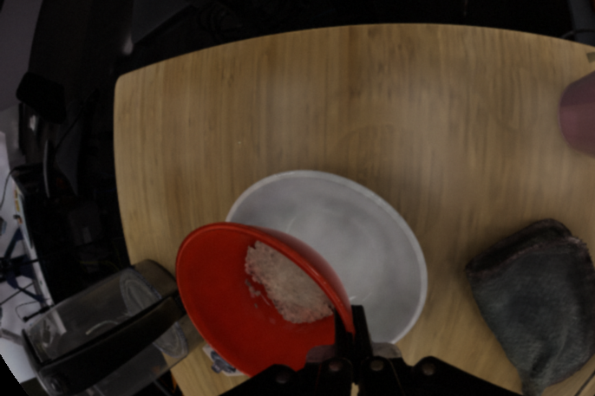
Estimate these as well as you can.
Prompt: how far up or down should you move the gripper, in its own frame, to line up on the clear glass kettle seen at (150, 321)?
Response: down 0.077 m

Prompt: What lateral offset separates the grey cloth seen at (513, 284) from the gripper's fingertips?
Response: right 0.134 m

Prompt: Horizontal alignment with the clear glass kettle requires moving which way, left or right?
Response: left

